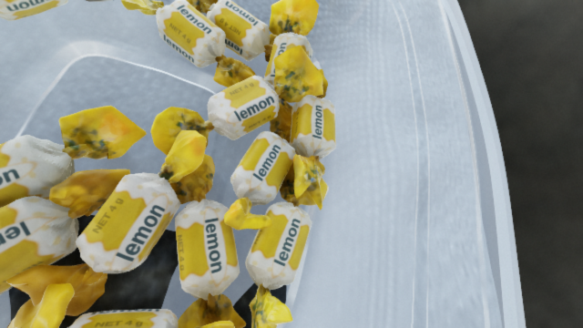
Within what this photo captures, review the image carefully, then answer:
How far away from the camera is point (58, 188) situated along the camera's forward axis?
2.28 inches

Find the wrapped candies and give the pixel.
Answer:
(49, 318)

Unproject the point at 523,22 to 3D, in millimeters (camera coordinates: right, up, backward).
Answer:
(240, 147, -255)

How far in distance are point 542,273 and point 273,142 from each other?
170 millimetres

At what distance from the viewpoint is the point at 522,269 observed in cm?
13.3

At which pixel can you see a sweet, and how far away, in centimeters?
(271,163), 7.8 centimeters

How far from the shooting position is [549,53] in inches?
9.87

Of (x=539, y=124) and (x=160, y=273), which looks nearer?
(x=160, y=273)

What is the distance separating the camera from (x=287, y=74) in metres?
0.09

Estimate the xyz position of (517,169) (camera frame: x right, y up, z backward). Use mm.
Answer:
(150, -4, -163)

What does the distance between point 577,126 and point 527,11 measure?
0.479 feet

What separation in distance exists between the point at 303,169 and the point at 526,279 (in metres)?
0.14

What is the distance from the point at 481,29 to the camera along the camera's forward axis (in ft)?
0.71

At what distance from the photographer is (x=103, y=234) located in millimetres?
58

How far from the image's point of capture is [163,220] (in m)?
0.06

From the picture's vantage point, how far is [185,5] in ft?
0.29

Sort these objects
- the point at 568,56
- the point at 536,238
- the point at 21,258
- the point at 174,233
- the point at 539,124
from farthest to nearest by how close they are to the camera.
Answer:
the point at 568,56
the point at 539,124
the point at 536,238
the point at 174,233
the point at 21,258

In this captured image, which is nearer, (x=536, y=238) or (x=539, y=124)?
(x=536, y=238)
